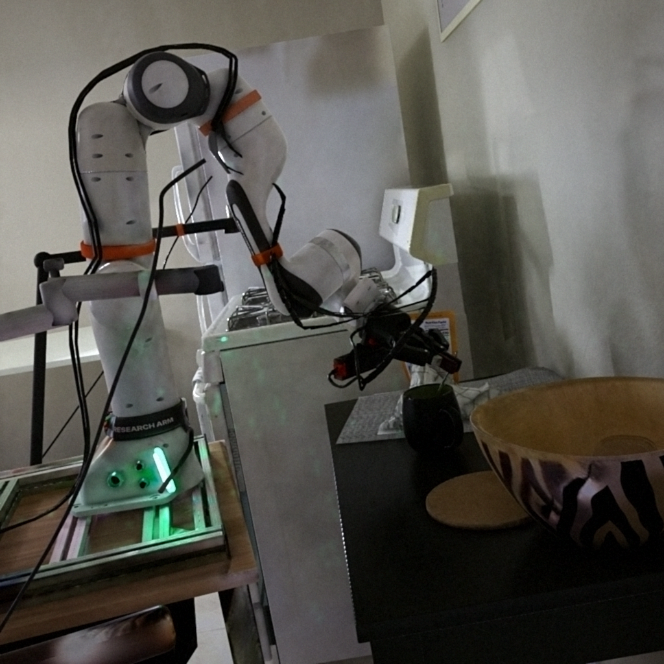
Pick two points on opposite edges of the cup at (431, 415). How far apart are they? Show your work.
True span ≈ 13.3 cm
Edges: (427, 383), (437, 455)
Span in the image = sqrt((437 - 427)^2 + (455 - 383)^2) = 73 px
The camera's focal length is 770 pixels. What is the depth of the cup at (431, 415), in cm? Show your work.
Depth = focal length * true span / span in the image = 770 * 13.3 / 73 = 140.3 cm
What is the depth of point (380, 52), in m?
2.477
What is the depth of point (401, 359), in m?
1.277
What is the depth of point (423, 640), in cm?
89.1
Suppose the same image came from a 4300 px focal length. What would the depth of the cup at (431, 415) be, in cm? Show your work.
Depth = focal length * true span / span in the image = 4300 * 13.3 / 73 = 783.4 cm
